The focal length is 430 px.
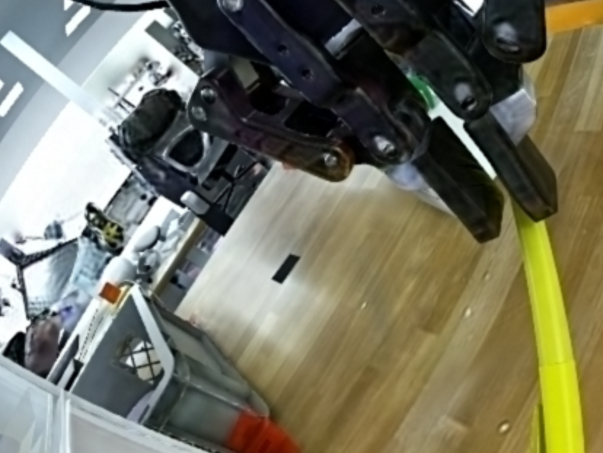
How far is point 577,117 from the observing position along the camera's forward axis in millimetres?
321

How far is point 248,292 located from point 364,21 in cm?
51.9

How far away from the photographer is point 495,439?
229 millimetres

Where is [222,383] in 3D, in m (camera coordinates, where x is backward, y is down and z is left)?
(-0.413, 0.159, 0.081)

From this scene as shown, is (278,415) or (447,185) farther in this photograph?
(278,415)

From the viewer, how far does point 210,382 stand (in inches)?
15.97

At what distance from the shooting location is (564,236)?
0.902ft

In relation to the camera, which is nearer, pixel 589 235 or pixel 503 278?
pixel 589 235

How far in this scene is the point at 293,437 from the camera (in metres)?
0.359

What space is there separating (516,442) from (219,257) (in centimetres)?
58.8

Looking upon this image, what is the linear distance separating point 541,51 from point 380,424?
0.293 metres

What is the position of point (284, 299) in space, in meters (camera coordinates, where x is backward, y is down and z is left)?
(-0.505, 0.086, 0.020)

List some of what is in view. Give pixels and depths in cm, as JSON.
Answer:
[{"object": "gray plastic bin", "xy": [213, 396], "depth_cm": 36.1}, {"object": "yellow marker", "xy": [538, 245], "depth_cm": 11.6}]

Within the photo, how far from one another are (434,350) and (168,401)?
22.7 cm

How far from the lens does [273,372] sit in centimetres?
43.8

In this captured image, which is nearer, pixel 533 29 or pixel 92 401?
pixel 533 29

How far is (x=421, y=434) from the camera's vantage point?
271mm

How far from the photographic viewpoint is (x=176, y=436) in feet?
1.103
